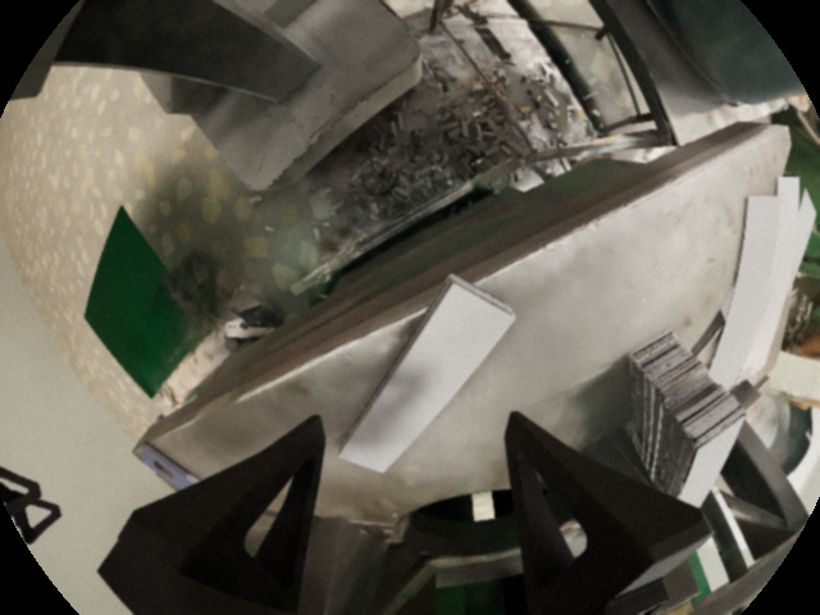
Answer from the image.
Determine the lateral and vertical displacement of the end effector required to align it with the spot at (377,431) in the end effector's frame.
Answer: It's 2.3 cm left and 6.2 cm down.
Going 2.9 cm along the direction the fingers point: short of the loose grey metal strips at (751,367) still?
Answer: yes
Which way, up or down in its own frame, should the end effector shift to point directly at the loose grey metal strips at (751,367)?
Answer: Move down.
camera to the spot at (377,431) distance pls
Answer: Somewhere near 18.5 cm.
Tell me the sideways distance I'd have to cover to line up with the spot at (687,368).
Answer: From here, 16.2 cm right.
